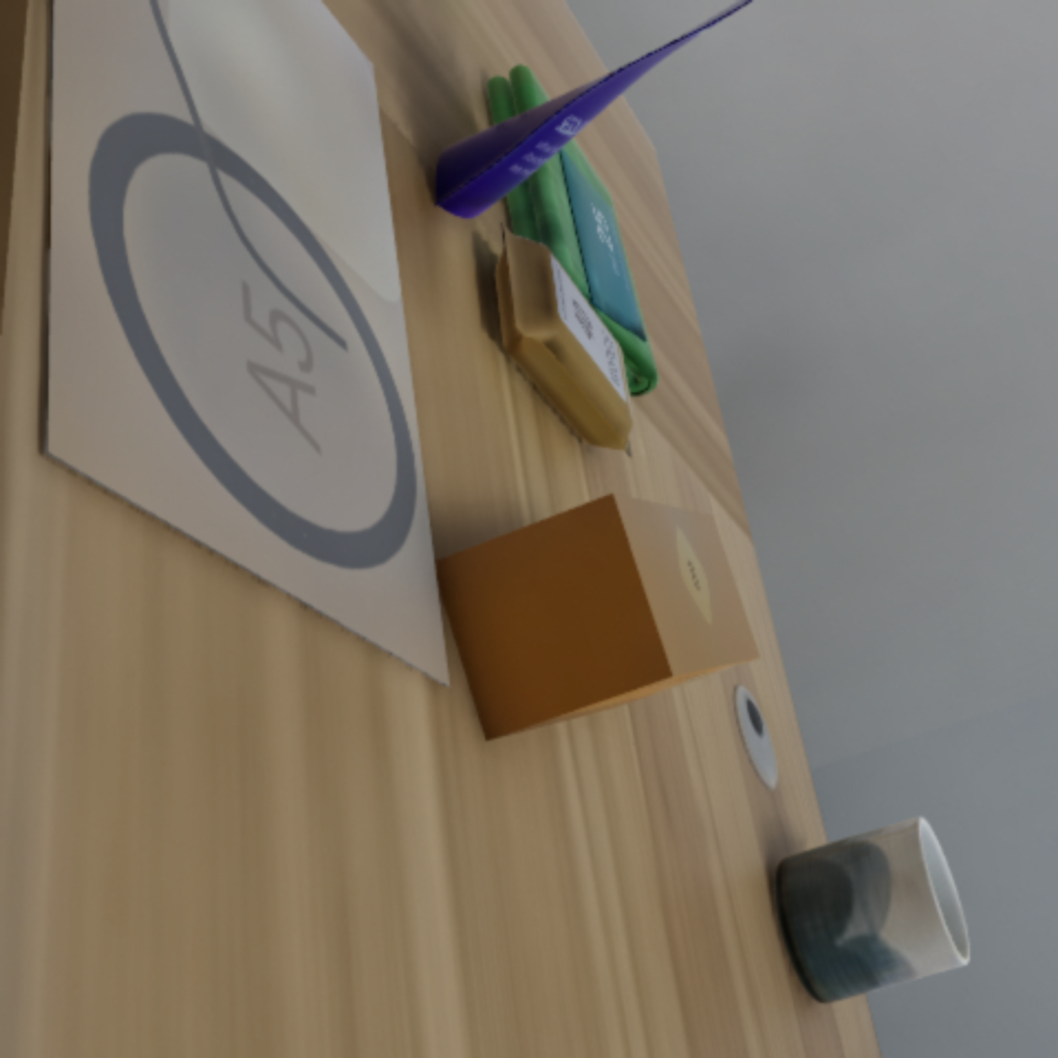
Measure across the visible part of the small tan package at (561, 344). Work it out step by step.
Physical size ~ 12.0 cm
Endpoints: (498, 259), (628, 436)
Size in pixels = sqrt((628 - 498)**2 + (436 - 259)**2) = 220 px
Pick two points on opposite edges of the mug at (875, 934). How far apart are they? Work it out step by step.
Physical size ~ 8.9 cm
Endpoints: (847, 837), (891, 987)
Size in pixels = sqrt((891 - 847)**2 + (987 - 837)**2) = 156 px
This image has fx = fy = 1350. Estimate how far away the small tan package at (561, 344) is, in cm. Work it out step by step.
Distance = focal length * physical size / size in pixels = 1350 * 12.0 / 220 = 73.6 cm
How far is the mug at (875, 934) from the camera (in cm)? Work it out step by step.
Distance = focal length * physical size / size in pixels = 1350 * 8.9 / 156 = 77.0 cm
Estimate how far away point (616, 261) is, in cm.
84.9
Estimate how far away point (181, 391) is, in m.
0.396
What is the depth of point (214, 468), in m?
0.398
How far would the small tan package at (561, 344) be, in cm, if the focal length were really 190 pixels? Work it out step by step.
Distance = focal length * physical size / size in pixels = 190 * 12.0 / 220 = 10.4 cm
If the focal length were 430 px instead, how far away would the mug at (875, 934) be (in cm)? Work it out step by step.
Distance = focal length * physical size / size in pixels = 430 * 8.9 / 156 = 24.5 cm
